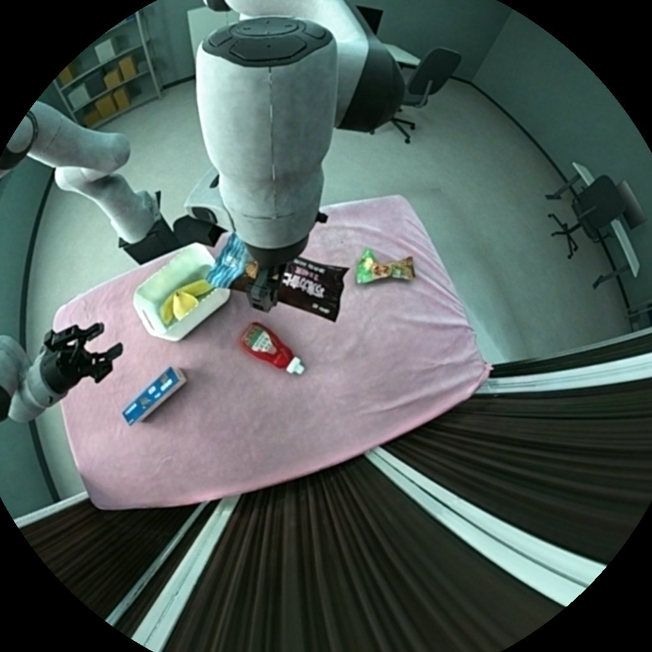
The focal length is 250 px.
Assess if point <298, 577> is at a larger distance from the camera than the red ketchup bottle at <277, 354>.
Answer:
No
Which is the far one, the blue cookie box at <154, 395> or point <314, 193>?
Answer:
The blue cookie box at <154, 395>
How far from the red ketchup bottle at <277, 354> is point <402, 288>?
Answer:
16.4 inches
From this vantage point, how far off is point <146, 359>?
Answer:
23.3 inches
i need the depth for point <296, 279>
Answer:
14.2 inches
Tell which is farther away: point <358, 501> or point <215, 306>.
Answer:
Point <215, 306>
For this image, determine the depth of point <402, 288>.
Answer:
29.1 inches
